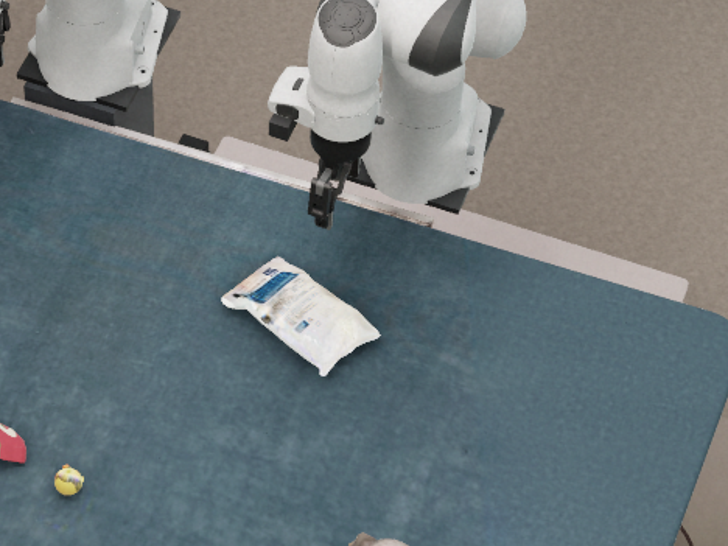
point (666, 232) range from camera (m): 5.0
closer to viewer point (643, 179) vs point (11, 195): point (11, 195)
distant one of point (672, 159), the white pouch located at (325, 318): point (672, 159)
